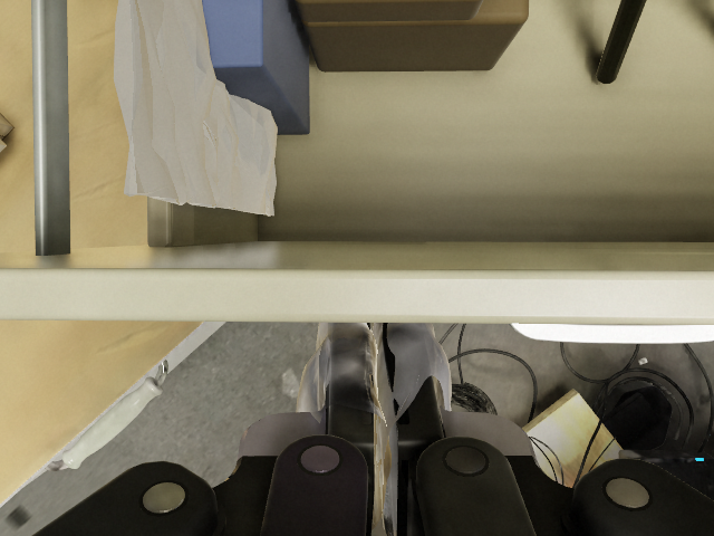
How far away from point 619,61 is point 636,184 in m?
0.061

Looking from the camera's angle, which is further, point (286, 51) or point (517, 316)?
point (286, 51)

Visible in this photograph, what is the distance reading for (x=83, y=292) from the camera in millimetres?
93

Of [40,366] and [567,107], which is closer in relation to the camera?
[567,107]

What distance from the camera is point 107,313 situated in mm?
93

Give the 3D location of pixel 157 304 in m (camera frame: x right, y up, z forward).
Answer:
(-0.024, -0.004, 0.092)

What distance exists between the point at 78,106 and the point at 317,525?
498 millimetres

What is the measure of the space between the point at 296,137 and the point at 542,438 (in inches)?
41.43

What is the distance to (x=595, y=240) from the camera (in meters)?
0.373

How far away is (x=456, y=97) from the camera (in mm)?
372

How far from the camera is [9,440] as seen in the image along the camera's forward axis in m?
0.535

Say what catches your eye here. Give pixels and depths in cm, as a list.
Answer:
- small black tripod [618, 36]: 32.9 cm

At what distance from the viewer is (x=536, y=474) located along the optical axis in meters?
0.100

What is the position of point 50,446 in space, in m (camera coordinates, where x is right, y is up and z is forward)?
(-0.219, -0.127, 0.535)

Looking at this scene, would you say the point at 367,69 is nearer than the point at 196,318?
No

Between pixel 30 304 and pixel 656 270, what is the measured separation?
7.6 centimetres

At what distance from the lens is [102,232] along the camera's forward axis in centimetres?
52.7

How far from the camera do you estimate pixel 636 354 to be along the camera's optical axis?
1.417m
